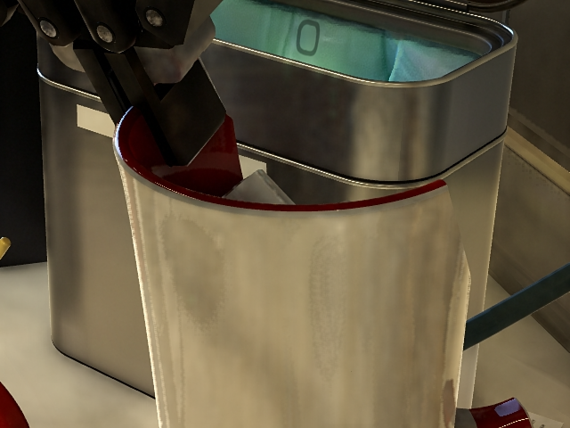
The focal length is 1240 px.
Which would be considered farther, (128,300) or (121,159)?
(128,300)

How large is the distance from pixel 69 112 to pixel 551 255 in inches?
11.83

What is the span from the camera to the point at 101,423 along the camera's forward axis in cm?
65.7

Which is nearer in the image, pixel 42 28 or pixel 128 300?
pixel 42 28

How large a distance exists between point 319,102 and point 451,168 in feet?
0.226

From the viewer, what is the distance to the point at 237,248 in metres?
0.258

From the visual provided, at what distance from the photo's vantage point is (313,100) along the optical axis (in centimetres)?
54.2

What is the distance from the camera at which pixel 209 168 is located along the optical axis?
0.326 m

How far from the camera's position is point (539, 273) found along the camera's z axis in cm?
76.0

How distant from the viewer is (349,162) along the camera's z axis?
0.543 m

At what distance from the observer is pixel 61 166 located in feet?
2.155

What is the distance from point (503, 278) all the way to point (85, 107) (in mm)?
313

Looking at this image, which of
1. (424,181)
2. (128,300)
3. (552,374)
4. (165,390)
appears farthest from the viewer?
(552,374)

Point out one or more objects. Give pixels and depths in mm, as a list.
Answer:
- dark teal cable (509,309): 404 mm

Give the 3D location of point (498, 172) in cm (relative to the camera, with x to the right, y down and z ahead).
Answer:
(10.5, -2.0, 60.9)

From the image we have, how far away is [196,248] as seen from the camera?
0.263m

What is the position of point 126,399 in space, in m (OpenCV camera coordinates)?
(-0.087, 0.101, 0.678)

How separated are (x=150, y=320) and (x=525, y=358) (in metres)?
0.474
